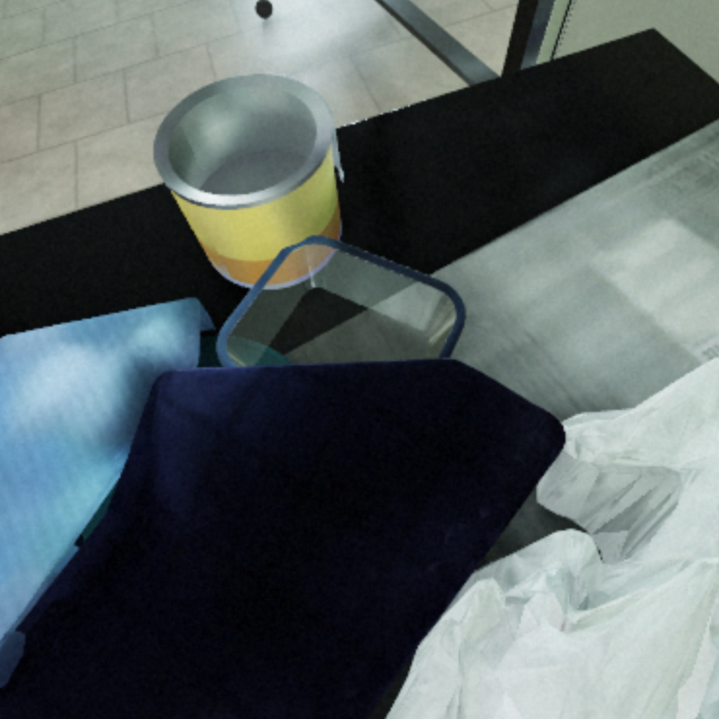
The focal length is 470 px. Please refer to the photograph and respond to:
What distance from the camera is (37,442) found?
0.555ft

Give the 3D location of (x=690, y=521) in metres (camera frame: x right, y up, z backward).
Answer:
(0.088, -0.042, -0.147)

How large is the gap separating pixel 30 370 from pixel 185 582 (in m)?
0.104

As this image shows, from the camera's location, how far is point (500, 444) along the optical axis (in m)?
0.162

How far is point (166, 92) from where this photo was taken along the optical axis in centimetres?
137.8

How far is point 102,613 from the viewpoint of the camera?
16.7 cm

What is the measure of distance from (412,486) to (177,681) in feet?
0.325

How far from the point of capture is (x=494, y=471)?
0.529 ft

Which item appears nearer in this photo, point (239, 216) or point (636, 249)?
point (239, 216)

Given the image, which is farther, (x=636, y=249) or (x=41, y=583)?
(x=636, y=249)

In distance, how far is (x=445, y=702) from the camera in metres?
0.121

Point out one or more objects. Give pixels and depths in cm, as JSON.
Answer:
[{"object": "dark cloth", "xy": [162, 628], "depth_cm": 16.5}, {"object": "open cylindrical container", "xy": [247, 170], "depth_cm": 22.7}]

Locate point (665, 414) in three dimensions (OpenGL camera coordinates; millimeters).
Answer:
(92, -15, -161)

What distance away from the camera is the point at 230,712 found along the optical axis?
158mm

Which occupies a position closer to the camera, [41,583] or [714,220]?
[41,583]

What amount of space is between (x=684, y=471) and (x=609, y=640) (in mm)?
62

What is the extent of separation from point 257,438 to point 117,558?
73mm

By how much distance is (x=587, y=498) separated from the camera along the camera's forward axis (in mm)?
176
